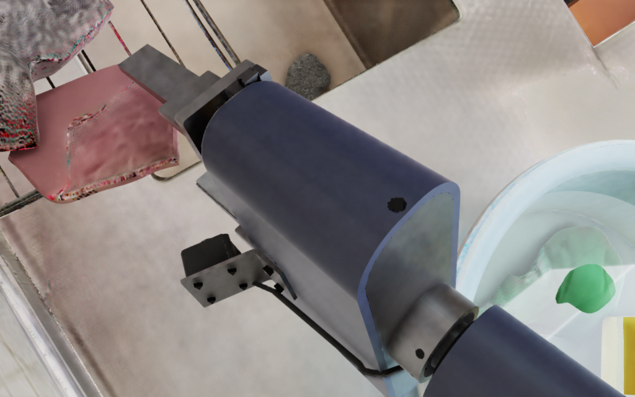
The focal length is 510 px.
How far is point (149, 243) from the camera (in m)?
0.422
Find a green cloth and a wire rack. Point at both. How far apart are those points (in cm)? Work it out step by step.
Green cloth: pixel (587, 286), depth ≈ 42.9 cm
Wire rack: pixel (23, 203), depth ≈ 30.2 cm
Gap across the image ≈ 40.5 cm
Depth gap = 42.9 - 30.2 = 12.7 cm
Total distance = √(gap across the image² + depth gap²) = √(40.5² + 12.7²) = 42.4 cm
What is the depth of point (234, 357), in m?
0.422
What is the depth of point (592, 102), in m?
0.554
